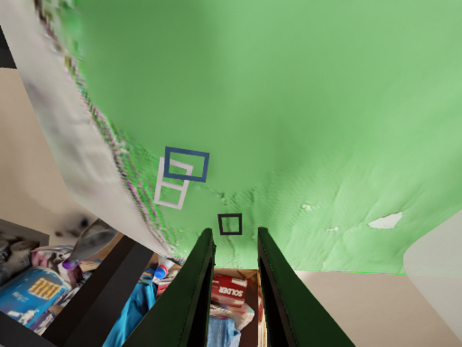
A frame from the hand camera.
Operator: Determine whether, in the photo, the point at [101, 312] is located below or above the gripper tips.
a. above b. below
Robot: b
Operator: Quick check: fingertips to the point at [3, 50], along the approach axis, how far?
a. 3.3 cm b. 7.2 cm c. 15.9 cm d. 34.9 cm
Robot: c
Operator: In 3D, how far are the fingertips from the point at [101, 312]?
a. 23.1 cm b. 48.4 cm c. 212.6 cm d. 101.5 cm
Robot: a
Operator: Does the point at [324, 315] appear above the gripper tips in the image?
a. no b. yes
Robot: a
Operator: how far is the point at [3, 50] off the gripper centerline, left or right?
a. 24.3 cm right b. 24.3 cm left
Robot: b
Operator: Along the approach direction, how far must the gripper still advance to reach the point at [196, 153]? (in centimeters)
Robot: 0.6 cm
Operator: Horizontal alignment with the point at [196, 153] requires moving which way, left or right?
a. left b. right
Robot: a
